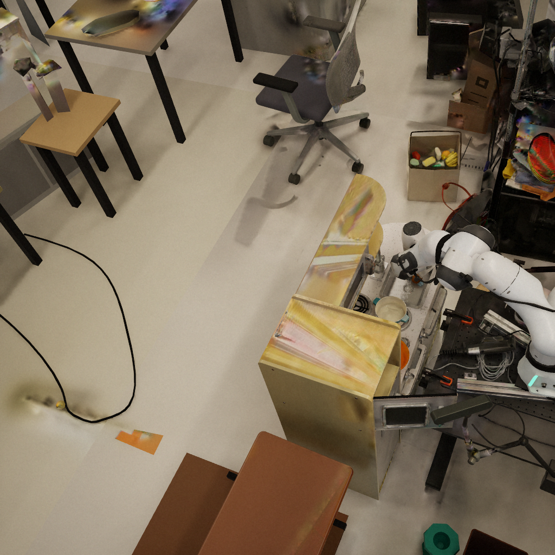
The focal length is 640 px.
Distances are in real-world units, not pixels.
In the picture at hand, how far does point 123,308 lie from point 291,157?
1398mm

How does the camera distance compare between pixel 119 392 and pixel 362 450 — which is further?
pixel 119 392

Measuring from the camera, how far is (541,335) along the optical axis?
1.842m

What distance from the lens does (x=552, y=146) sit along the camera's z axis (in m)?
3.003

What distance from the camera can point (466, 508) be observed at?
2.690m

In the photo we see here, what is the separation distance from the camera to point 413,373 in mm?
2602

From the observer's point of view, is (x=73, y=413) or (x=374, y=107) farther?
(x=374, y=107)

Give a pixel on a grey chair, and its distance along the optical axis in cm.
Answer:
(289,86), 336.1 cm

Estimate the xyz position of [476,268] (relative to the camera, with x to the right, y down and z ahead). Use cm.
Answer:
(58.4, -2.6, 189.0)

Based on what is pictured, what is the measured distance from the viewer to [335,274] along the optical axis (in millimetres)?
2265

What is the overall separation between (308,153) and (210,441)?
5.996ft

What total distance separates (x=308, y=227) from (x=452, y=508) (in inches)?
66.66

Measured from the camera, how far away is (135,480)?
9.759ft

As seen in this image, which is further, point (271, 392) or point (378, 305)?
point (378, 305)

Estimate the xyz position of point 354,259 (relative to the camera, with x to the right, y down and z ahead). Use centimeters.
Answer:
(27.3, -6.3, 229.0)

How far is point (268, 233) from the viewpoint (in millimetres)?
3710

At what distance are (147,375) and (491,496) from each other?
5.637ft

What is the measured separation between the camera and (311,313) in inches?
85.17
